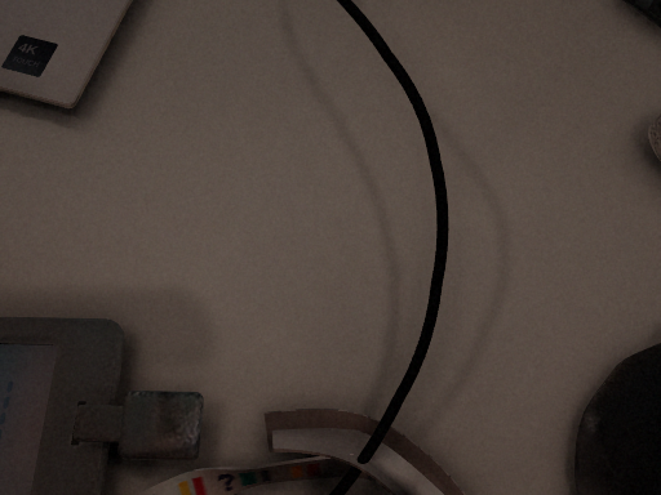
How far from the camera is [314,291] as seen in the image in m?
0.25

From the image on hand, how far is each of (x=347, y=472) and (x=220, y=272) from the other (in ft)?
0.27

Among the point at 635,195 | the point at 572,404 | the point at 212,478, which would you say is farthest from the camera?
the point at 635,195

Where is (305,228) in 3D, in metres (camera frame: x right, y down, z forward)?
(-0.009, -0.007, 0.260)

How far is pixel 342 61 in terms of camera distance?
0.29 meters

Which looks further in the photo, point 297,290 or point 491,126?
point 491,126

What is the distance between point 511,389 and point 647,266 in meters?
0.07

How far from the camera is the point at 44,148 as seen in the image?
0.27m

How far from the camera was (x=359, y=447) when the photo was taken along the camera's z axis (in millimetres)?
214

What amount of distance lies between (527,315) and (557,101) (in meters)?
0.09

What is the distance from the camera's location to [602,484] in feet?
0.71

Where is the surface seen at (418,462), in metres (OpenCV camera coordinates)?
(0.027, 0.064, 0.217)

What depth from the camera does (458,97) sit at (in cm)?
28.7

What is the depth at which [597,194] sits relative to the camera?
270 millimetres

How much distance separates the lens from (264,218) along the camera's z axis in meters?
0.26

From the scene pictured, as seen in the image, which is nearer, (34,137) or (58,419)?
(58,419)

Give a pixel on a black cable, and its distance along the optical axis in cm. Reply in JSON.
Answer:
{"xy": [418, 351], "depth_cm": 21.0}

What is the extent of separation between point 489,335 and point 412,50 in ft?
0.41
